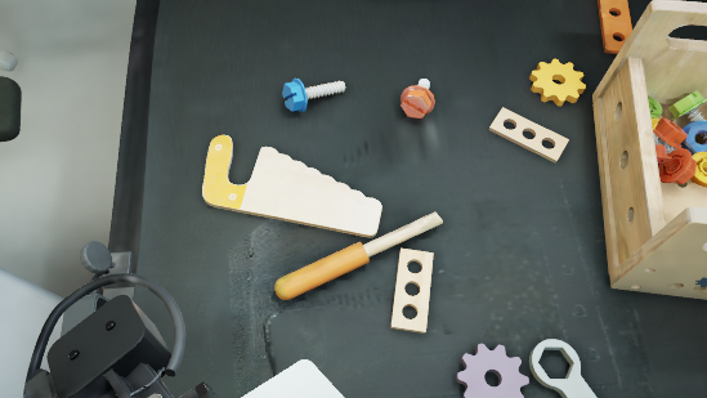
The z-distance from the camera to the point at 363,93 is 59.1 centimetres.
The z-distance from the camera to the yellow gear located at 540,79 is 59.0 centimetres.
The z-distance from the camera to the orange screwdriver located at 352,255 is 48.6 centimetres.
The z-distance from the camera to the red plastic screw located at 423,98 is 54.9 centimetres.
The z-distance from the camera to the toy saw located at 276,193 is 52.7 centimetres.
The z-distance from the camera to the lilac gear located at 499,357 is 45.8 centimetres.
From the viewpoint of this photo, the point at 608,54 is 61.9 centimetres away.
